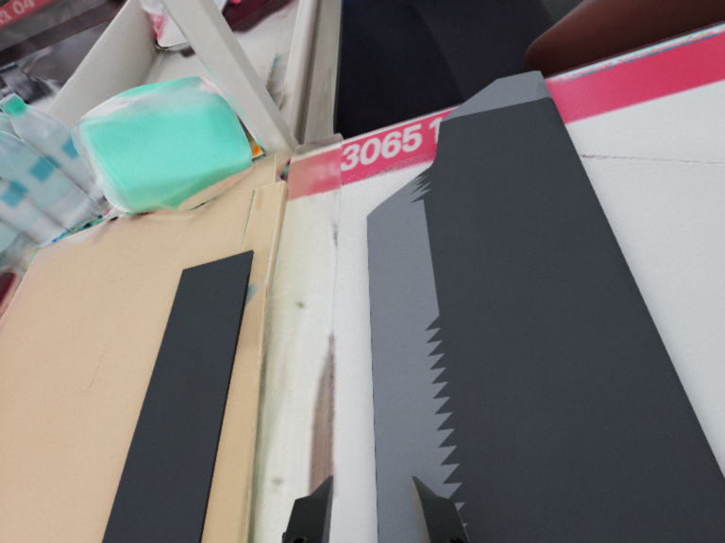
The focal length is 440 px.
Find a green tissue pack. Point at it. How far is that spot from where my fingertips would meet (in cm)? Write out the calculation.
Where the fingertips would meet: pixel (371, 477), depth ≈ 19.9 cm
Green tissue pack: pixel (173, 146), depth ≈ 44.7 cm
Forward = object depth - fingertip depth = 44.7 - 19.9 = 24.8 cm
Right of the fingertips ≈ -19.8 cm
Down from the fingertips ≈ -22.3 cm
Distance = √(forward² + right² + down²) = √(24.8² + (-19.8)² + (-22.3)²) = 38.8 cm
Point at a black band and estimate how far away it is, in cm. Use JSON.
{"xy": [211, 323], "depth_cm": 36.9}
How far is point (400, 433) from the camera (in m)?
0.258
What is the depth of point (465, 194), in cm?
34.4
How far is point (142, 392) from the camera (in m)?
0.362
